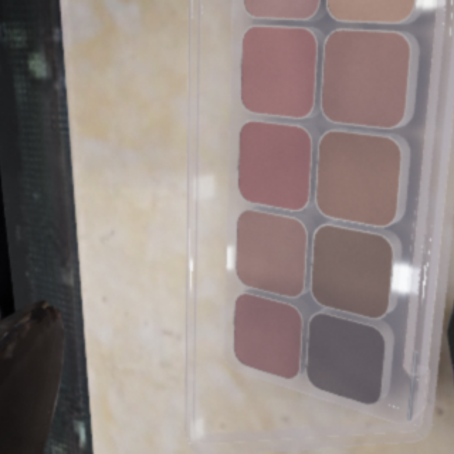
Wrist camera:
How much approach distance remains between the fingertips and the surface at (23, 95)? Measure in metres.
About 0.089m.
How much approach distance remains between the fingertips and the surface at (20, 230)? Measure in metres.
About 0.066m.
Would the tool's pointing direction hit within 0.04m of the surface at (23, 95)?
No.
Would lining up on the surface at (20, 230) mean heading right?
No.
